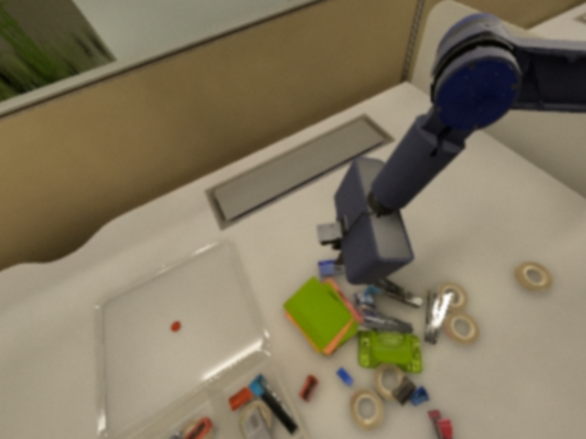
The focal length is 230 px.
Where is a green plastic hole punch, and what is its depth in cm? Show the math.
Pixel: (390, 348)
Edges: (357, 348), (421, 354)
Apparent size = √((421 - 357)² + (354 - 348)²) = 64 px
Real size ≈ 10.1 cm
Distance = focal length × real size / apparent size = 230 × 10.1 / 64 = 36.3 cm
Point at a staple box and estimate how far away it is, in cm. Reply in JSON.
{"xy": [251, 429], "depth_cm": 33.8}
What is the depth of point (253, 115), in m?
0.60
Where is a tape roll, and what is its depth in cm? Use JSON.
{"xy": [463, 298], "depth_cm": 40.6}
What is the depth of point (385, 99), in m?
0.71
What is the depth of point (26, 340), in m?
0.46
